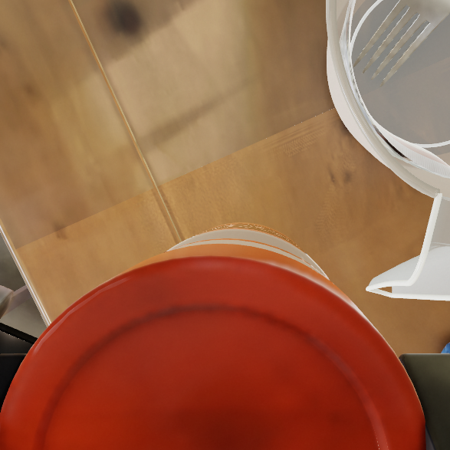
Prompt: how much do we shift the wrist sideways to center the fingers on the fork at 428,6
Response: 3.4 in to the right, roughly.

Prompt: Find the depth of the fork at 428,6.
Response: Looks like 10.3 in.

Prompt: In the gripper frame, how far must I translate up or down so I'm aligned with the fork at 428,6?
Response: Nudge it 1.2 in up.

